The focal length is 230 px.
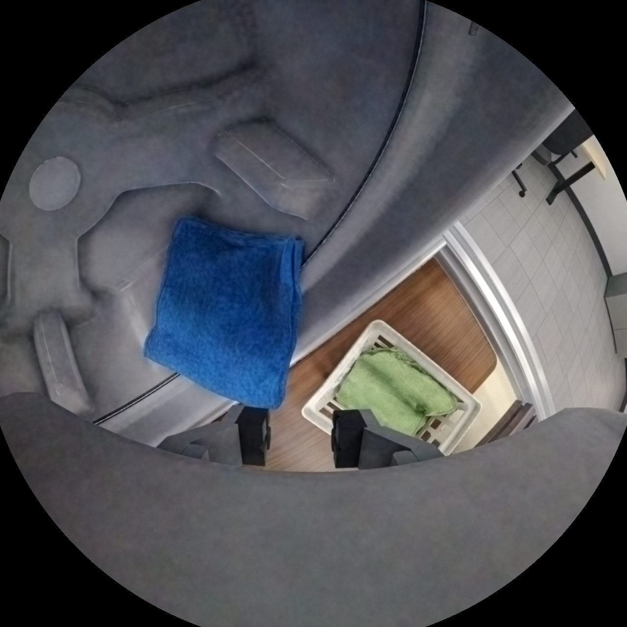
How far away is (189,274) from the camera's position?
0.132 meters

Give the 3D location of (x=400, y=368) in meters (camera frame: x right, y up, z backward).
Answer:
(0.080, -0.051, -0.197)

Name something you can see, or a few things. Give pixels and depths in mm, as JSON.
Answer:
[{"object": "green cloth", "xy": [377, 378], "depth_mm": 224}, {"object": "washing machine", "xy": [470, 111], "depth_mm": 37}, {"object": "blue cloth", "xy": [252, 338], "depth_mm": 127}, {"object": "white basket", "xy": [329, 394], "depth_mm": 220}]

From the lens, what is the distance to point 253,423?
68 millimetres

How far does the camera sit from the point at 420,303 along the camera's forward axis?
24.3cm

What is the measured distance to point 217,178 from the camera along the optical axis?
113mm

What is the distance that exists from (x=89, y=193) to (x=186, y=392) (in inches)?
5.71

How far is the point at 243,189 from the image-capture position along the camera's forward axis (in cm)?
12.7

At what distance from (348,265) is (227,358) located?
89mm

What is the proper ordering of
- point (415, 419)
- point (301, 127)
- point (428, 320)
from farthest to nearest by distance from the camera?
point (428, 320) → point (415, 419) → point (301, 127)

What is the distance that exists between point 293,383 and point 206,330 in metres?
0.134

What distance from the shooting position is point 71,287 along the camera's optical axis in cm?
8.4

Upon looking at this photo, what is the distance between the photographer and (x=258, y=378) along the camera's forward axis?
12.5 cm

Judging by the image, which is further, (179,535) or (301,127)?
(301,127)

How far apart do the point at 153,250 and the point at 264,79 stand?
139 millimetres

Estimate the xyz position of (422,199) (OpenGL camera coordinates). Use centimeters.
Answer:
(4.5, 4.6, -7.8)

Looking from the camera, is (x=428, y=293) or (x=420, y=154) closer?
(x=420, y=154)

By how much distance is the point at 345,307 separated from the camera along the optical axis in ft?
0.454
